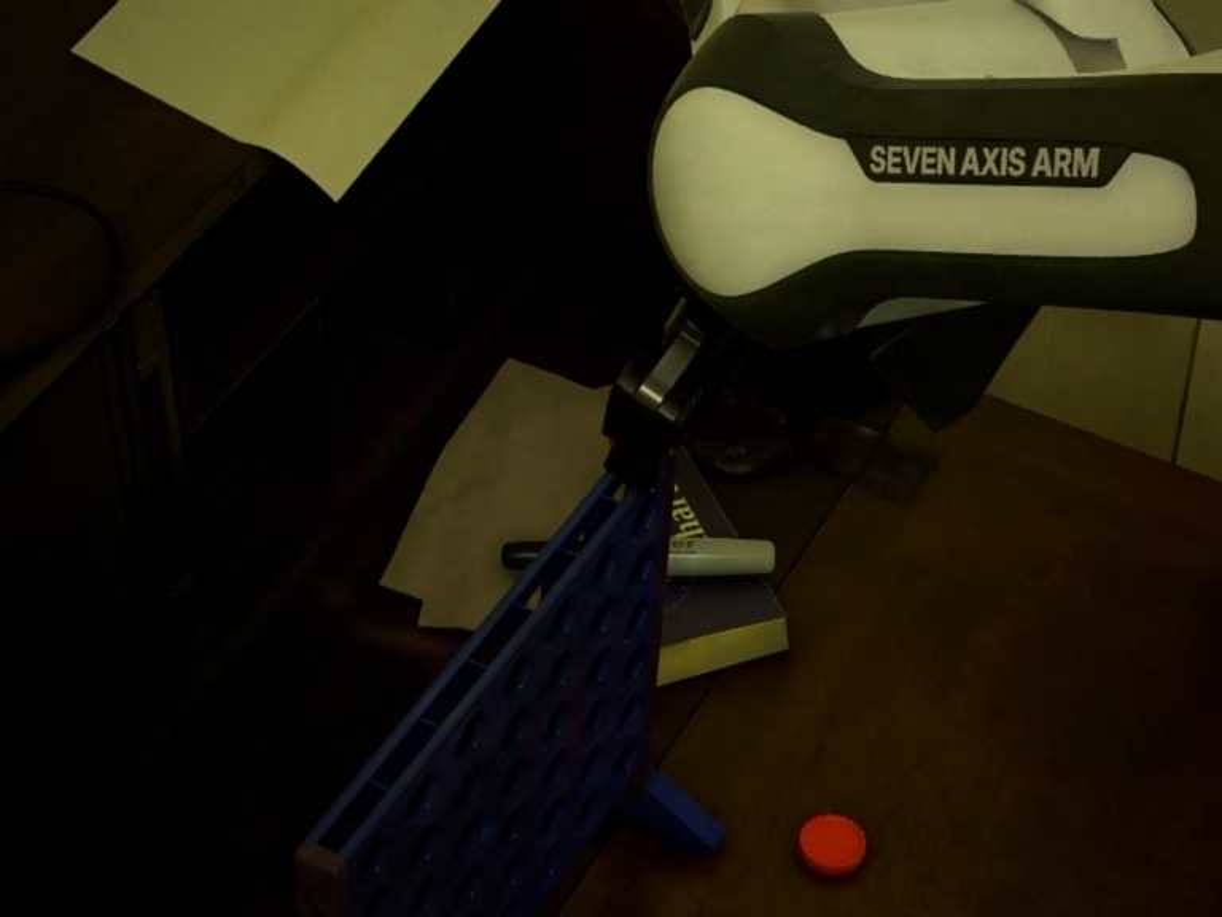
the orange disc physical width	3 cm
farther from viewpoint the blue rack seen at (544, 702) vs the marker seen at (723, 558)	the marker
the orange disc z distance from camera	135 cm
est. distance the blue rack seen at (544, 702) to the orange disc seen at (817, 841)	24 cm
